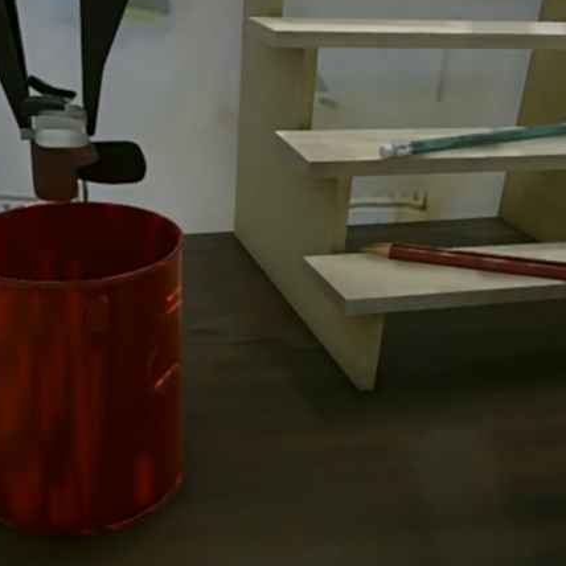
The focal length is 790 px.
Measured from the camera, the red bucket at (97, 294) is 30.1 cm away.
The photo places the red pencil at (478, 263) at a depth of 47.3 cm.
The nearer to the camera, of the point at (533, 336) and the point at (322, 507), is the point at (322, 507).
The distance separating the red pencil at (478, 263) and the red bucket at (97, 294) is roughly 25.4 cm.
